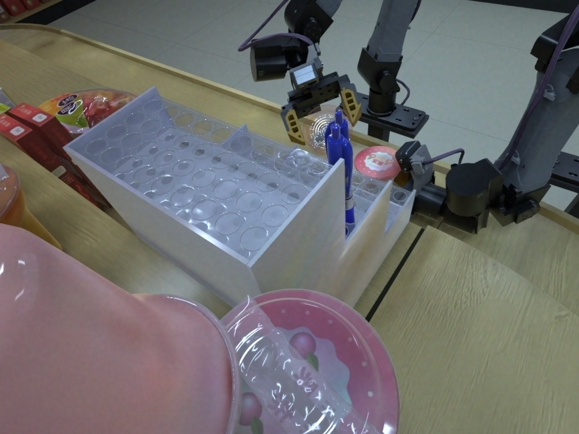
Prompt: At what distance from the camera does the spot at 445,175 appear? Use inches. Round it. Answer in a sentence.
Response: I'd estimate 27 inches.

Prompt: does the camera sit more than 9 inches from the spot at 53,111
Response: Yes

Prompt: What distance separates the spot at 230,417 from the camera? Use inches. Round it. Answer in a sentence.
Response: The camera is 5 inches from the spot at 230,417.

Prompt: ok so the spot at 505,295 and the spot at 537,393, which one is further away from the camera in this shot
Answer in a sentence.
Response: The spot at 505,295 sits farther back.

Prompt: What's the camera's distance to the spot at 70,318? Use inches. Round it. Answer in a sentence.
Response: The spot at 70,318 sits about 3 inches away.

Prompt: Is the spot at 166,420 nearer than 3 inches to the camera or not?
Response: No

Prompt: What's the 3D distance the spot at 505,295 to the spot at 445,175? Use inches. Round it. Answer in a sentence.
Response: I'd say 14 inches.

